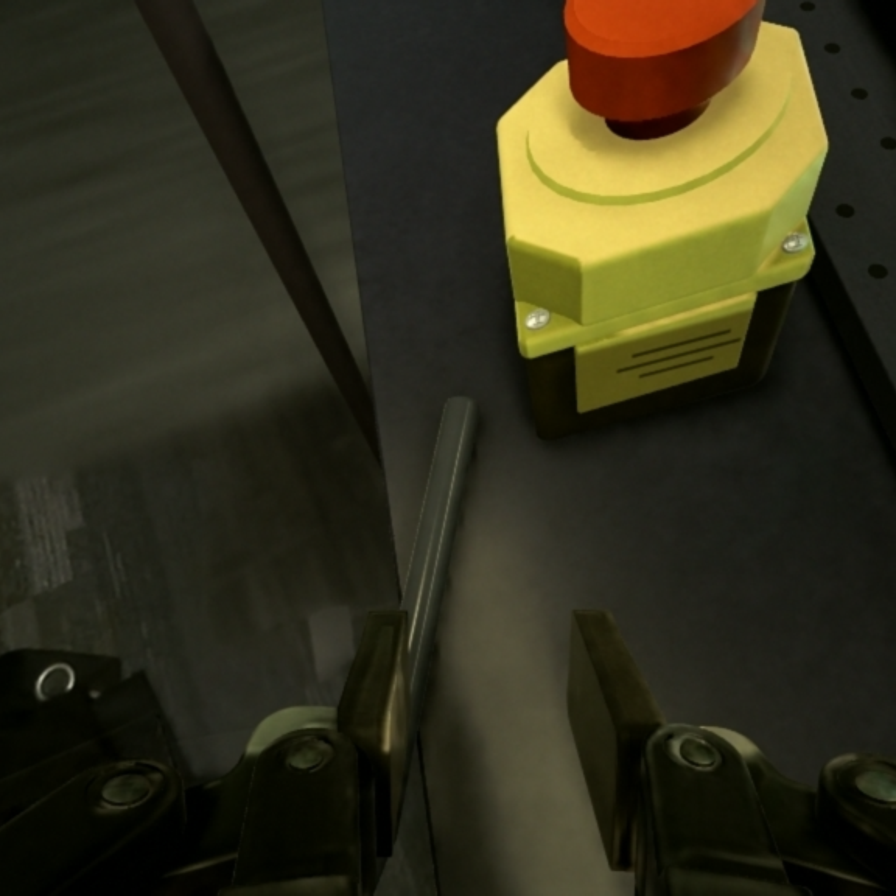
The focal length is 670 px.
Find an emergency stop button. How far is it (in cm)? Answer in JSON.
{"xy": [668, 235], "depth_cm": 15.1}
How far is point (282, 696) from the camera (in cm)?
98.3
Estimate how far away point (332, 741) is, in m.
0.080
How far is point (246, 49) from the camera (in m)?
1.596
